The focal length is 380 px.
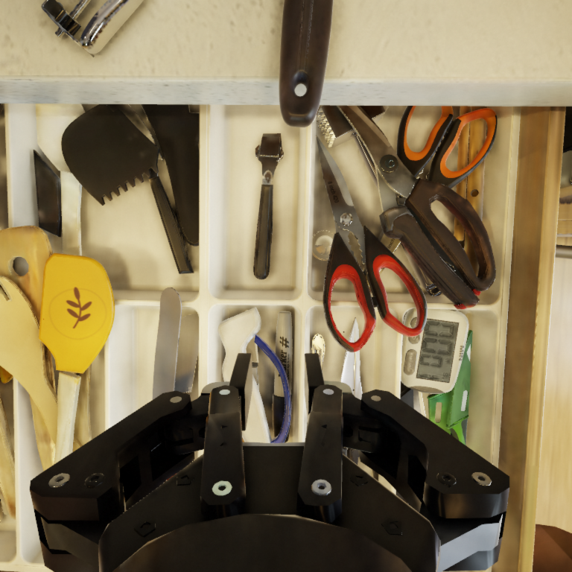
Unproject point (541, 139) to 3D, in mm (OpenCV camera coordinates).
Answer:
(210, -121, 317)

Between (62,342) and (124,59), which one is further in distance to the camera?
(62,342)

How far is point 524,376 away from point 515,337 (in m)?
0.036

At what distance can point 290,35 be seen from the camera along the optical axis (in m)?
0.226

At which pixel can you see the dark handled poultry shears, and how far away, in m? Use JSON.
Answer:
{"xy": [436, 262], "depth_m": 0.344}

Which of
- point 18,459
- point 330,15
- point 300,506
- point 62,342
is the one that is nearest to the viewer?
point 300,506

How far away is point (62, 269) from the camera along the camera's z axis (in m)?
0.352

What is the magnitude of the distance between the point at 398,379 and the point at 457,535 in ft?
0.903

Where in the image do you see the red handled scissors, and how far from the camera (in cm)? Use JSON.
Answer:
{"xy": [373, 260], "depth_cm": 35.8}

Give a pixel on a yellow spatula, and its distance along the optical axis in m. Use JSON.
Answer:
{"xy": [91, 302], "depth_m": 0.359}

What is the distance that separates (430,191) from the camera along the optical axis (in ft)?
1.143

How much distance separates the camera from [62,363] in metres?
0.364

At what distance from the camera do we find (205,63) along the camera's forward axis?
247 mm

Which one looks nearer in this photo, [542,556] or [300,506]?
[300,506]

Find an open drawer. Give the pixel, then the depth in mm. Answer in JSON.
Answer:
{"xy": [526, 458], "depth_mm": 328}

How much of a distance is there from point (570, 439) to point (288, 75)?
4.616ft

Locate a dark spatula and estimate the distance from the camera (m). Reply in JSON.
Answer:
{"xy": [312, 21], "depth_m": 0.226}

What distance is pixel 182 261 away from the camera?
1.293 feet

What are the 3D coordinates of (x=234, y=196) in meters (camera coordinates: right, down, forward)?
(-0.054, -0.094, 0.405)

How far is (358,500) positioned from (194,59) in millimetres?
261

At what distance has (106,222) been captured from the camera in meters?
0.410

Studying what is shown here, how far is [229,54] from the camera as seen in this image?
246 millimetres
